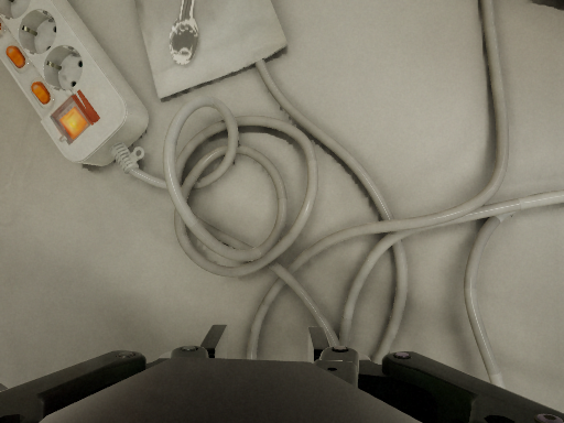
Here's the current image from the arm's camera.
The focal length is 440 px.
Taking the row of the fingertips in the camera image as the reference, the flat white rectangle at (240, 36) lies above it.
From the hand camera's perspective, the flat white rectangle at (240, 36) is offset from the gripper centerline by 8.2 inches up.
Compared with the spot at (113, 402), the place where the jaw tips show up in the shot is higher.
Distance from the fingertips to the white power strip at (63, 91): 12.1 inches.
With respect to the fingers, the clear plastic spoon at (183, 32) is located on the left.
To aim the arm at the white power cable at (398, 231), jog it 3.5 inches to the right and 1.9 inches up.
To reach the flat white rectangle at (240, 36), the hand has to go left.
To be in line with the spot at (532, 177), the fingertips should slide 7.5 inches to the right.
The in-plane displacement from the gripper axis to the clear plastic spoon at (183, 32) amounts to 3.1 inches to the left and 8.5 inches up.
